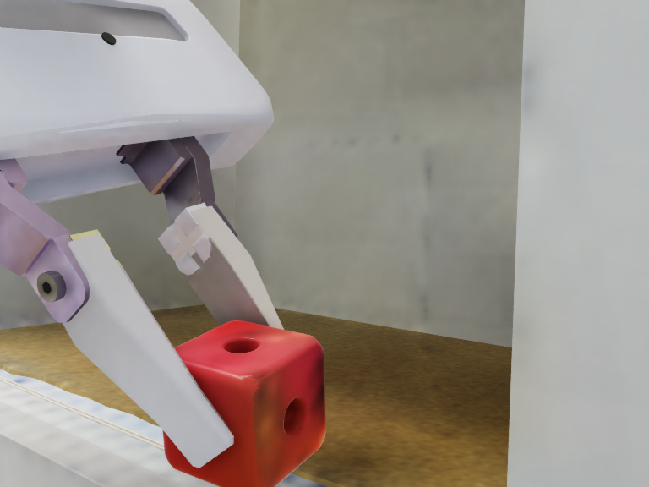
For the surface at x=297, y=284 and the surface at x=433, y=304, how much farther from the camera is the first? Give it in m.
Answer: 0.103 metres
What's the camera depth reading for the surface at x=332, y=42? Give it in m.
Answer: 0.644 metres
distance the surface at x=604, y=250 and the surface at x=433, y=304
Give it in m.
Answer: 0.434 metres
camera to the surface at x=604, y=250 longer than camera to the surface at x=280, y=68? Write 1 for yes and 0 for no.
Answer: 0
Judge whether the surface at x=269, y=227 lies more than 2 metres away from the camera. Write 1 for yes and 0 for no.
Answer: 0
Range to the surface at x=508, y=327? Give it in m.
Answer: 0.534 metres
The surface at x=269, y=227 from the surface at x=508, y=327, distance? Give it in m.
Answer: 0.286 metres
